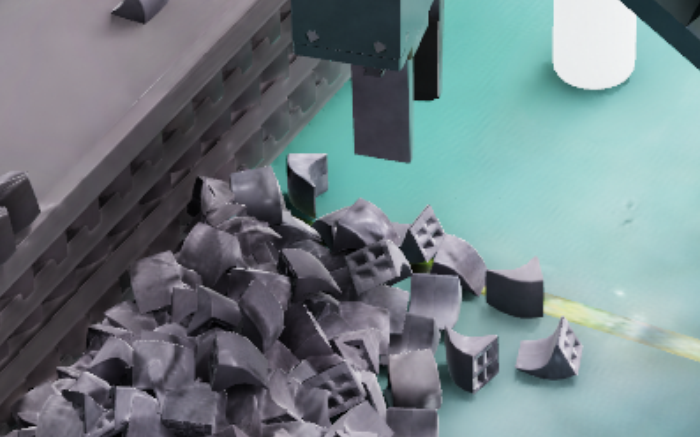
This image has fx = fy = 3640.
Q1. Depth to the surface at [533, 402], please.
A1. 1.51 m.

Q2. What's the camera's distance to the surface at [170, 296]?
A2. 1.52 m.

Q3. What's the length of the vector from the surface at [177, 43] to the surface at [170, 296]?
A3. 0.11 m.

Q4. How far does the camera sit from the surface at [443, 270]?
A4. 1.56 m.

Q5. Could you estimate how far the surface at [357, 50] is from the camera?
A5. 1.40 m.

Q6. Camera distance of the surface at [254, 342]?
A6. 1.48 m.

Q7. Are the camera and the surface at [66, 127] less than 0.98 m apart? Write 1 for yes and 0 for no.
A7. 0

